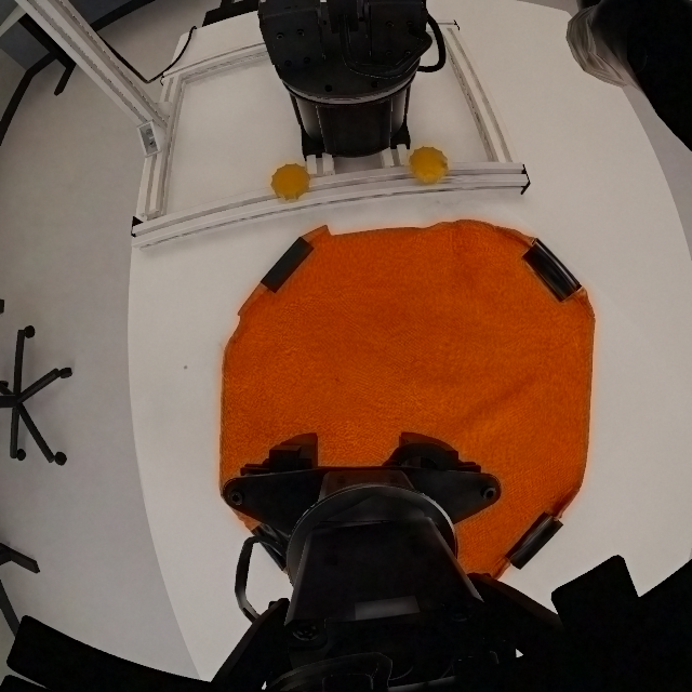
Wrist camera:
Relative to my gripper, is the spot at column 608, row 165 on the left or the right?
right
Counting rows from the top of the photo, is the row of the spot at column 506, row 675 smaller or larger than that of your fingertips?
larger
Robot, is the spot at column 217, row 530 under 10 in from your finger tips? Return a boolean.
true
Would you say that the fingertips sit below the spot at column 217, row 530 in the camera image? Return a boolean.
false
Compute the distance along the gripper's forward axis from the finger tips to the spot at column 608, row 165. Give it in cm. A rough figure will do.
4 cm
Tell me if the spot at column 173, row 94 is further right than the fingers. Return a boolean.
false
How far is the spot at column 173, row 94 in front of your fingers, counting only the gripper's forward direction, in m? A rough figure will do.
0.06 m
